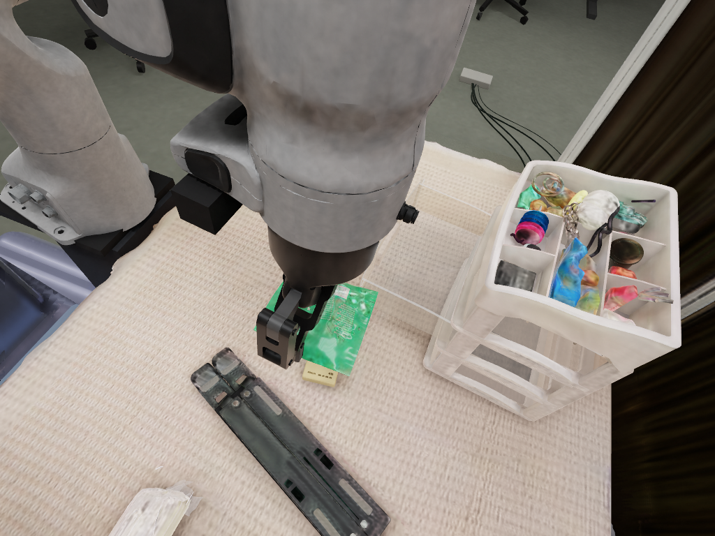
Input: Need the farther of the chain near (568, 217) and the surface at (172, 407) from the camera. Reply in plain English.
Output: Of the chain near (568, 217) and the surface at (172, 407), the one with the larger depth is the surface at (172, 407).
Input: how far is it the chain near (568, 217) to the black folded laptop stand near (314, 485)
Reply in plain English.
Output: The distance of the chain near (568, 217) from the black folded laptop stand near (314, 485) is about 38.8 cm.
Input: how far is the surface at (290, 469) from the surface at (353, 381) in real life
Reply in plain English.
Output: The distance of the surface at (353, 381) from the surface at (290, 469) is about 12.9 cm.
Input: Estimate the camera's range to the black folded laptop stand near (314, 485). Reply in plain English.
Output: The z-distance from the camera to the black folded laptop stand near (314, 485) is 41.4 cm.
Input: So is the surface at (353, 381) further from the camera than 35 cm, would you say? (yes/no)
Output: Yes
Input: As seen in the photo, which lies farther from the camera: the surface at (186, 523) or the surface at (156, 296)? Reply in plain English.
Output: Of the surface at (186, 523) and the surface at (156, 296), the more distant from the viewpoint is the surface at (156, 296).
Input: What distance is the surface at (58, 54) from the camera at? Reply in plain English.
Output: The surface at (58, 54) sits 42.8 cm from the camera.
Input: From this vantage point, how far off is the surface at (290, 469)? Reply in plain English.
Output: The estimated depth of the surface at (290, 469) from the camera is 42.0 cm.
